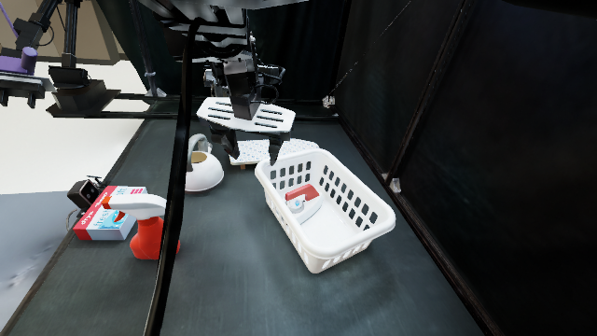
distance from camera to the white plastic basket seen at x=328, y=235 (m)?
0.545 meters.
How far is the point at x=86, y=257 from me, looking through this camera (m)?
Approximately 0.452 meters.
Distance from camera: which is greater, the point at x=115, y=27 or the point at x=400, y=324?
The point at x=115, y=27 is further away.
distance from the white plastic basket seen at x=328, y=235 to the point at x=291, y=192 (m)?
Around 0.127 meters.
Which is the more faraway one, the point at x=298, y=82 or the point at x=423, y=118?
The more distant is the point at x=298, y=82.
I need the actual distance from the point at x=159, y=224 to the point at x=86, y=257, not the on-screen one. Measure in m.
Somewhere around 0.165 meters.
